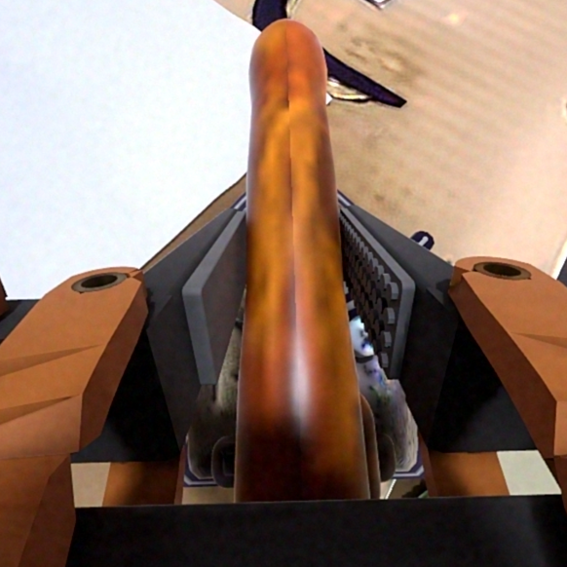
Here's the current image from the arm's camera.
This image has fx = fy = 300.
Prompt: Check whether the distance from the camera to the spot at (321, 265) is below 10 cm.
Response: yep

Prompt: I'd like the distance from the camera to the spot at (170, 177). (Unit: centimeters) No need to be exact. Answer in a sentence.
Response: The spot at (170, 177) has a depth from the camera of 23 cm.

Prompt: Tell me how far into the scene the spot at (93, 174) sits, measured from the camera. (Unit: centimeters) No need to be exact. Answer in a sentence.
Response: The spot at (93, 174) has a depth from the camera of 23 cm.

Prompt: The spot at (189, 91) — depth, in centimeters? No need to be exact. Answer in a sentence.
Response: Relative to the camera, the spot at (189, 91) sits at a depth of 25 cm.

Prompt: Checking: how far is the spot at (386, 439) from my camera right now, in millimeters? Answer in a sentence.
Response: Measured from the camera, the spot at (386, 439) is 133 mm away.

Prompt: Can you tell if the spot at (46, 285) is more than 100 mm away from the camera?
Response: yep

